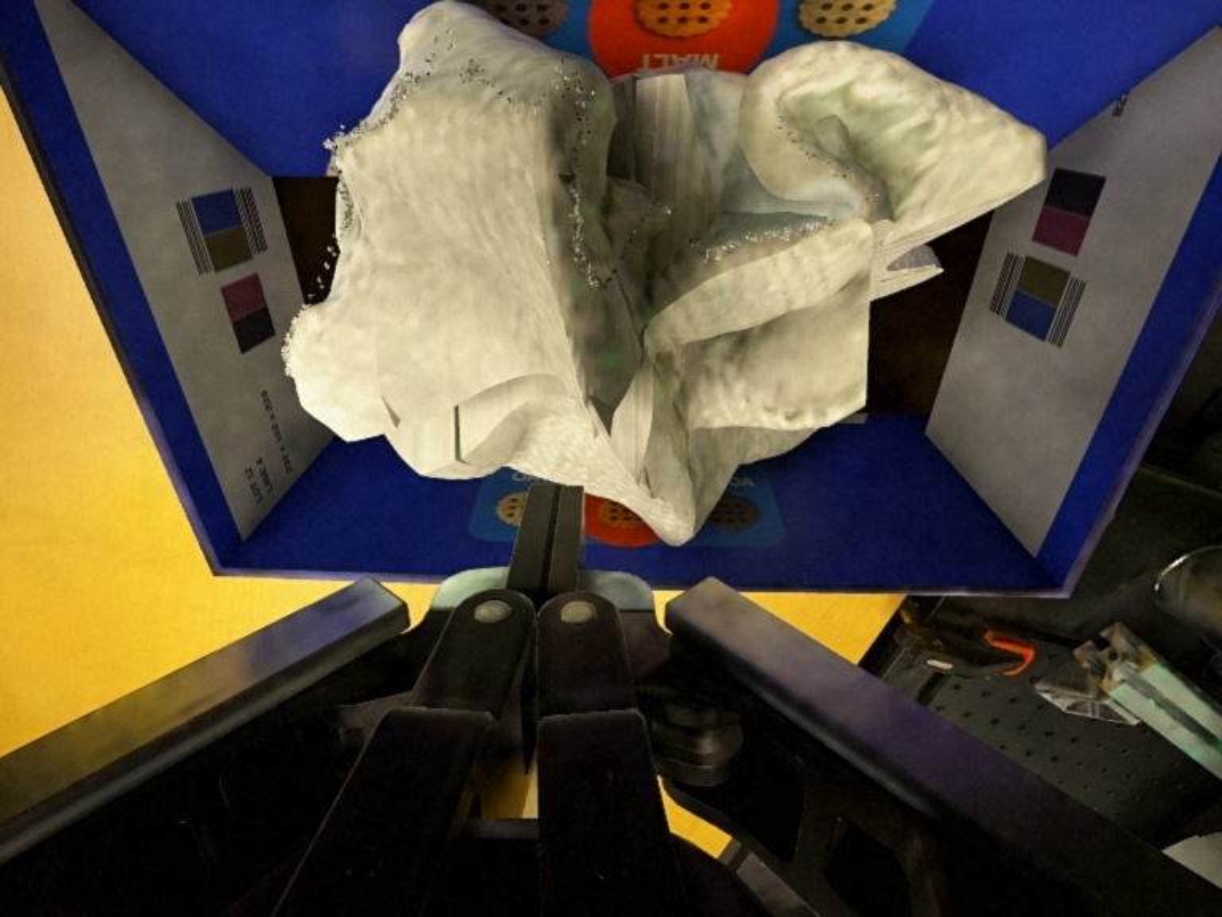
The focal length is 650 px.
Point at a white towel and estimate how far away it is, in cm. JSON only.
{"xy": [665, 253], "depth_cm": 13.4}
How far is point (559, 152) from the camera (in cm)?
9.6
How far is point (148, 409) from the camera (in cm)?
15.7
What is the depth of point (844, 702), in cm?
7.3
